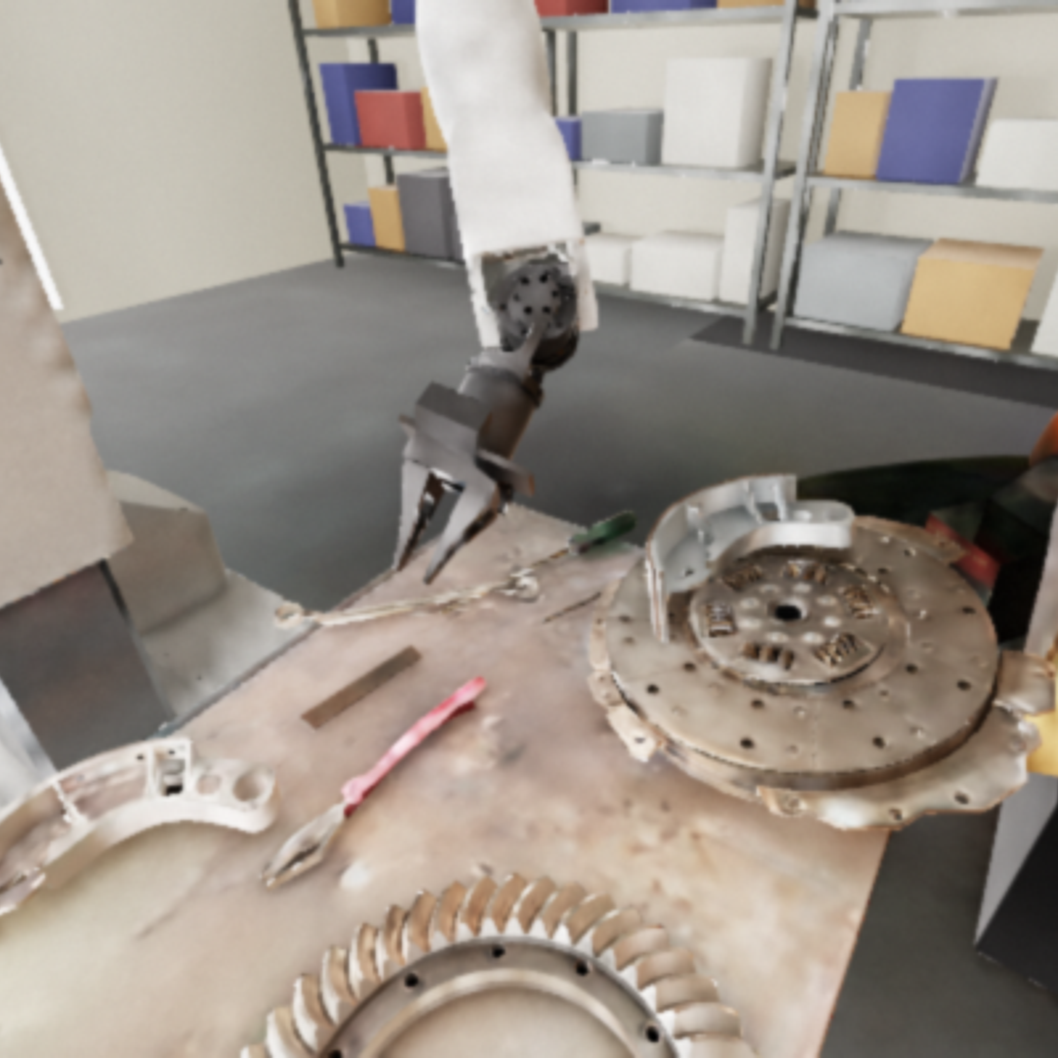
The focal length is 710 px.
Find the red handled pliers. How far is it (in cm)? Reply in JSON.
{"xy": [329, 829], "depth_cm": 50.8}
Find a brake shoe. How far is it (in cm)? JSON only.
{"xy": [728, 511], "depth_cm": 63.7}
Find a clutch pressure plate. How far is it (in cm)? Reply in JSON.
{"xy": [860, 800], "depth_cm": 45.9}
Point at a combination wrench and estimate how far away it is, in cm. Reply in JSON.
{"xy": [384, 609], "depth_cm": 71.5}
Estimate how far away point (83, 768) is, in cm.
50.3
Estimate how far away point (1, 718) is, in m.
0.63
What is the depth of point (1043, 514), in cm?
114.6
